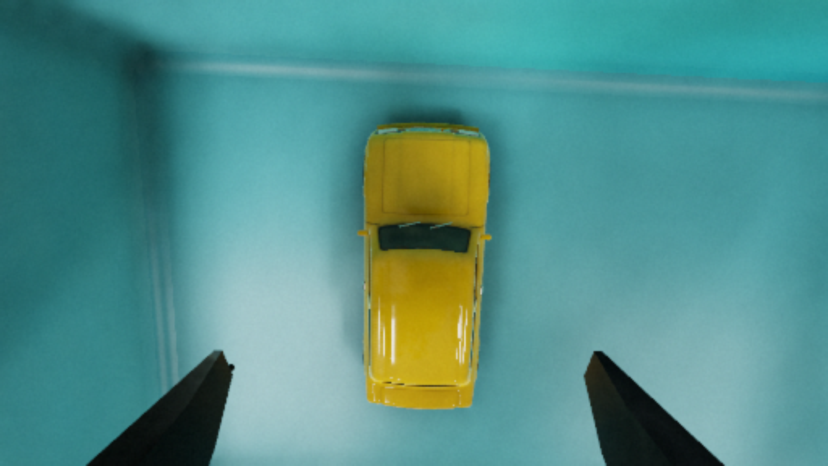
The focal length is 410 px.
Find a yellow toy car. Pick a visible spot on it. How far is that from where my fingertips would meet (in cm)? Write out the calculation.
Where the fingertips would meet: pixel (408, 363), depth ≈ 9.6 cm
Yellow toy car: pixel (421, 259), depth ≈ 12.5 cm
Ahead = object depth - fingertip depth = 12.5 - 9.6 = 2.9 cm
Right of the fingertips ≈ 0.4 cm
Down from the fingertips ≈ -2.3 cm
Distance = √(ahead² + right² + down²) = √(2.9² + 0.4² + (-2.3)²) = 3.7 cm
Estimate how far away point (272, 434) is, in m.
0.185
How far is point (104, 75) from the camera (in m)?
0.142
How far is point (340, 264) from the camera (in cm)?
16.7
